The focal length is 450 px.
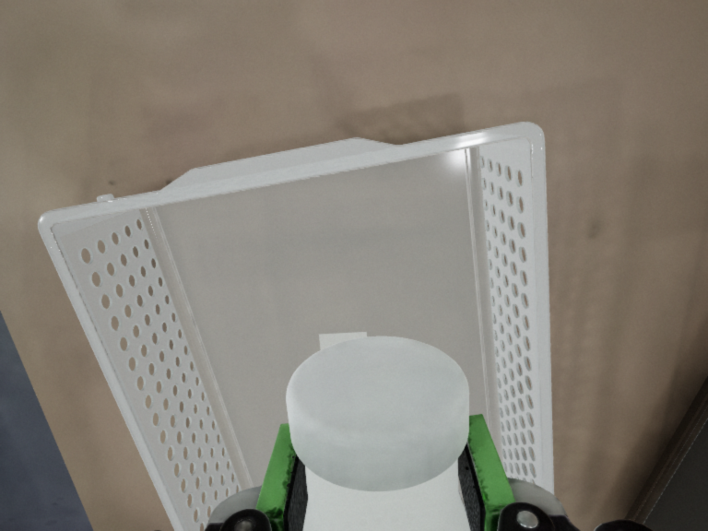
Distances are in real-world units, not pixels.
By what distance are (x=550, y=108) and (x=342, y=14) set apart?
120mm

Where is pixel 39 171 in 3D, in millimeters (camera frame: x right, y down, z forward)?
(-180, -54, 257)

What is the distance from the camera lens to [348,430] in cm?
11.0

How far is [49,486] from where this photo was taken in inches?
61.40

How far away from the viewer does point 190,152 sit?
0.252 m

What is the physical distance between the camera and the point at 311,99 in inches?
9.51

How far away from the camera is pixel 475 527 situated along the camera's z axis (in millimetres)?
119

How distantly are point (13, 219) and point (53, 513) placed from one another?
1837mm

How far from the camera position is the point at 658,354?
11.74 inches

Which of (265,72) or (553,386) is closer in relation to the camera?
(265,72)

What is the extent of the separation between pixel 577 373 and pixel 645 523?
0.154m

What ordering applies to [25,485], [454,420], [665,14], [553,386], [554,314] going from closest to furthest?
1. [454,420]
2. [665,14]
3. [554,314]
4. [553,386]
5. [25,485]

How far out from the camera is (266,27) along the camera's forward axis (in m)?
0.229

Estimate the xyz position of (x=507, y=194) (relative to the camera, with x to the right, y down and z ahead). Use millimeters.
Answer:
(73, -34, 215)

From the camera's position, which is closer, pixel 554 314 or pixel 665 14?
pixel 665 14

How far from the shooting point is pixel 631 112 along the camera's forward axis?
24.2 cm

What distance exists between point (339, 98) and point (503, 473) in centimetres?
19.5
